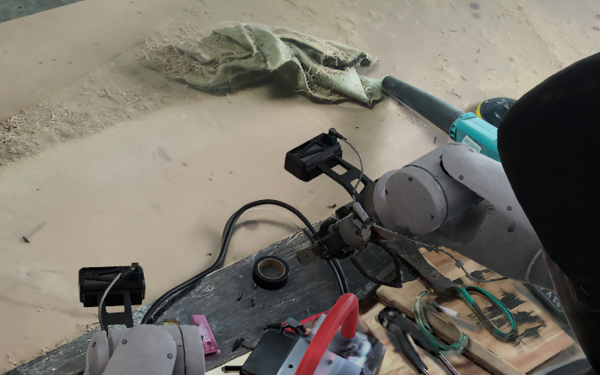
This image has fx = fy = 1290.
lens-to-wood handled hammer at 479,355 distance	1.66 meters
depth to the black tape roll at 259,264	1.72 meters
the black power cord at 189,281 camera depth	1.69 meters
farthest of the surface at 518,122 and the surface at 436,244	the surface at 436,244
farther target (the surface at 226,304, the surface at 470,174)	the surface at 226,304
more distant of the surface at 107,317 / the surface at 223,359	the surface at 223,359
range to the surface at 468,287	1.74 meters
